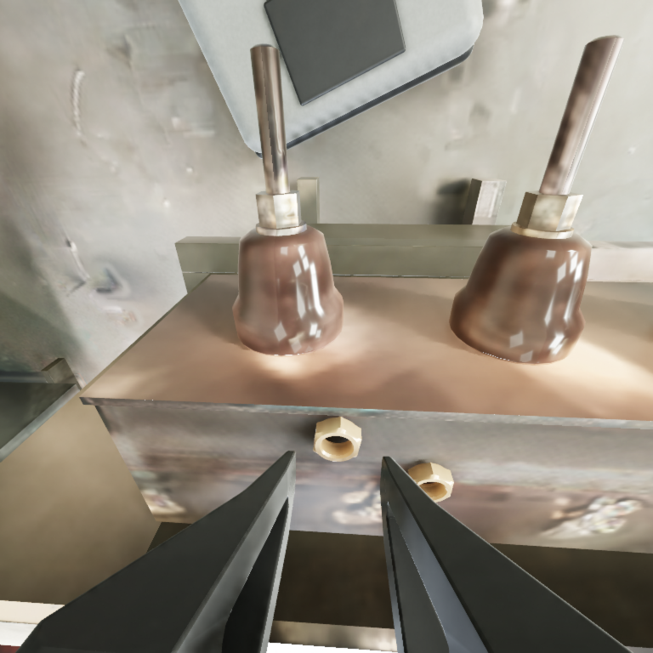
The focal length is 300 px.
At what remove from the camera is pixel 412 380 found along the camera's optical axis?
0.121 m

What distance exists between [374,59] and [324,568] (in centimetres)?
69.3

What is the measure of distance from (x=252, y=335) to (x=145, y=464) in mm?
76

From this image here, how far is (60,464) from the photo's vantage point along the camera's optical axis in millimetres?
191

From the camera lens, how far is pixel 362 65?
0.529 meters

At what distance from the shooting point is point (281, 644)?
0.092 metres

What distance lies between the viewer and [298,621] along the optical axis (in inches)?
5.01

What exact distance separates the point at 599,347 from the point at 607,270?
42.6 centimetres

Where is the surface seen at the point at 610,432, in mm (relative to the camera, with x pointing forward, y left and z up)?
(109, -102, -38)

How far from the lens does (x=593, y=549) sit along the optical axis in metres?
0.149

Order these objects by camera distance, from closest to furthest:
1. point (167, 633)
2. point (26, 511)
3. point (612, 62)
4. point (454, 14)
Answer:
point (167, 633)
point (612, 62)
point (26, 511)
point (454, 14)

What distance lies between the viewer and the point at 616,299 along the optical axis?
0.605ft

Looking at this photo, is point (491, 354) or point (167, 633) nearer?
point (167, 633)

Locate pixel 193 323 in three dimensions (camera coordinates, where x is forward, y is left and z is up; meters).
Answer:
(0.162, 0.071, 0.002)

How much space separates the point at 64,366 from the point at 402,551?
59.69 inches

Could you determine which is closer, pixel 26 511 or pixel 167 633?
pixel 167 633

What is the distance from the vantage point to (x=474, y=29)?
0.507 meters
